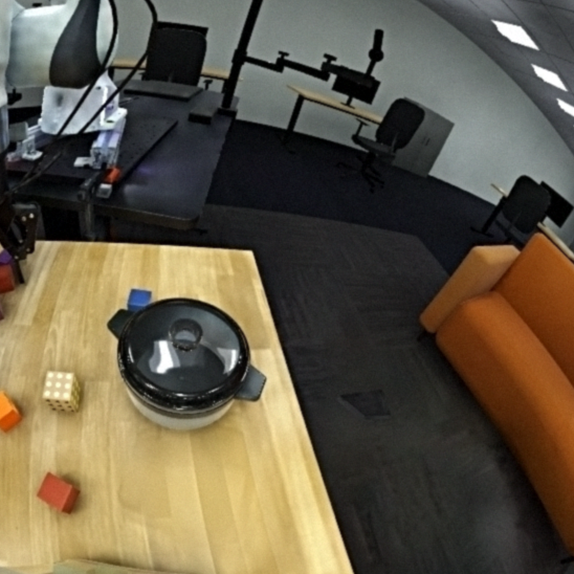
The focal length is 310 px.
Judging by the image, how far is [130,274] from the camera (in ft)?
1.247

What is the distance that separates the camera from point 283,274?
169.1cm

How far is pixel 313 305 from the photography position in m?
1.590

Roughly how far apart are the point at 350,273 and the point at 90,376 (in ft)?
5.785

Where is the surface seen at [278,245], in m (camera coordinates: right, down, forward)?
(-0.054, -0.254, 1.883)

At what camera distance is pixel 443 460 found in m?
1.112

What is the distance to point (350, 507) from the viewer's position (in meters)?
0.879

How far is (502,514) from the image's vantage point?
0.932 metres

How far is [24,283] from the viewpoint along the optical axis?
0.303m

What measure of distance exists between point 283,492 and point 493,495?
149.5cm

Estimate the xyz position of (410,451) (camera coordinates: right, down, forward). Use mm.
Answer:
(526, 696, 1110)

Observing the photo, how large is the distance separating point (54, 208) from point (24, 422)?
447mm

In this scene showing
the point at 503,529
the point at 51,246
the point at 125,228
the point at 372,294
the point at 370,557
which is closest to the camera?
the point at 51,246

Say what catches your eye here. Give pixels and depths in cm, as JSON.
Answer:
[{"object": "red cube", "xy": [3, 274], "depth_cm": 27.0}, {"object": "cookware", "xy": [202, 351], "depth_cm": 25.2}, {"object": "small puzzle cube", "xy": [64, 392], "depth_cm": 21.6}]

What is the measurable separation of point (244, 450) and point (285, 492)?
58 mm

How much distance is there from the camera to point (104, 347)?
0.294m

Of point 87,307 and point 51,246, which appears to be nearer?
point 87,307

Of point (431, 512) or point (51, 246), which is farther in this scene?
point (431, 512)
